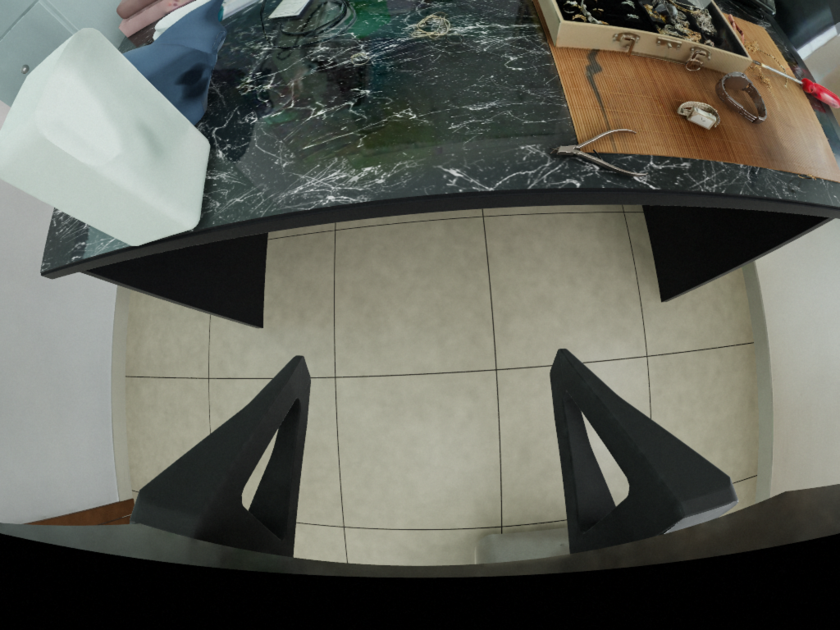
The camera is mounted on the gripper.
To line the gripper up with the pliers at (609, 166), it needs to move 0.17 meters right.
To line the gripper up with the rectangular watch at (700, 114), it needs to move 0.30 meters right.
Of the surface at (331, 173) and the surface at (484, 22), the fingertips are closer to the surface at (331, 173).
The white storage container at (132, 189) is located 0.31 meters from the end effector's fingertips.
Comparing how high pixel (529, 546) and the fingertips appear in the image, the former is lower.
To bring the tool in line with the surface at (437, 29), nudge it right.
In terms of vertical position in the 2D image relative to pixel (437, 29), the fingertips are further down.
